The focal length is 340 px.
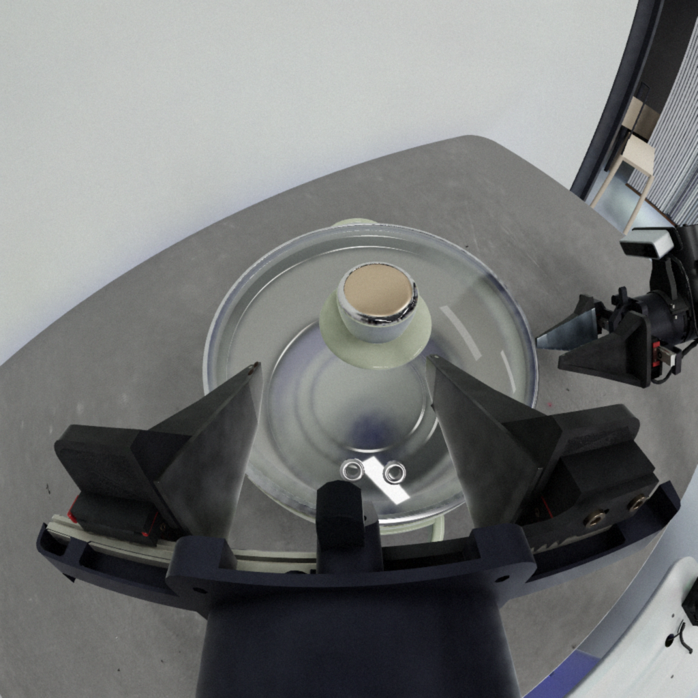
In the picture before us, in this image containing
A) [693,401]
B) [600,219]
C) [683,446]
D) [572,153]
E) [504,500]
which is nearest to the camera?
[504,500]

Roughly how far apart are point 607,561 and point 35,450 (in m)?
0.573

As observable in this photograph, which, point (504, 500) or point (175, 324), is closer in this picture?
point (504, 500)

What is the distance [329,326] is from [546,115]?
1092mm

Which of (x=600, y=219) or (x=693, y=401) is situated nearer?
(x=693, y=401)

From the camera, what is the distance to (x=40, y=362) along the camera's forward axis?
0.389m

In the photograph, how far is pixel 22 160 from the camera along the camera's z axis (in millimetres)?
238

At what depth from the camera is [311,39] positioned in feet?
1.143

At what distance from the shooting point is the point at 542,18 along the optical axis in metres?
0.444

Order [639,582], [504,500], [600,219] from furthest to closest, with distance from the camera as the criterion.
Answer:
1. [639,582]
2. [600,219]
3. [504,500]

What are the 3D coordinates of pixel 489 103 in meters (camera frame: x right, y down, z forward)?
(0.334, -0.585, 0.625)

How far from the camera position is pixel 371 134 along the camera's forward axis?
55.3 centimetres

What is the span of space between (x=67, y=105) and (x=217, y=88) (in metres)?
0.202

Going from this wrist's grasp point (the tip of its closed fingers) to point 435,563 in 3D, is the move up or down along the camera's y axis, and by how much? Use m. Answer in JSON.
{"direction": "down", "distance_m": 0.031}

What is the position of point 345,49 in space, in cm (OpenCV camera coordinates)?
(-0.5, -46.0, 38.5)

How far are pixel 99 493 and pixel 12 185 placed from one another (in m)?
0.476

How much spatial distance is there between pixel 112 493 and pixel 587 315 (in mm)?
380

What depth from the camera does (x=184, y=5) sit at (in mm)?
223

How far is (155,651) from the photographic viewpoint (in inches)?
8.53

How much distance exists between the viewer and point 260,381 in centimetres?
13.5

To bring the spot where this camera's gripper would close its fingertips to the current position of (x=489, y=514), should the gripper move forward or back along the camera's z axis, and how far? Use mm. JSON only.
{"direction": "back", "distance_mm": 52}

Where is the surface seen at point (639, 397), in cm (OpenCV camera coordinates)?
(39.6, 6.5, 34.6)

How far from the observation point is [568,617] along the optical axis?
0.747 ft

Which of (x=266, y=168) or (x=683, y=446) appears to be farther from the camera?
(x=266, y=168)

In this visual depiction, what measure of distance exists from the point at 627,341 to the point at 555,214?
420 mm

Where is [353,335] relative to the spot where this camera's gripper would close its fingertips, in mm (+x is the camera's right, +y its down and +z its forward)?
(4, -18, 57)

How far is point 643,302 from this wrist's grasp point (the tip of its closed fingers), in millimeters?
275
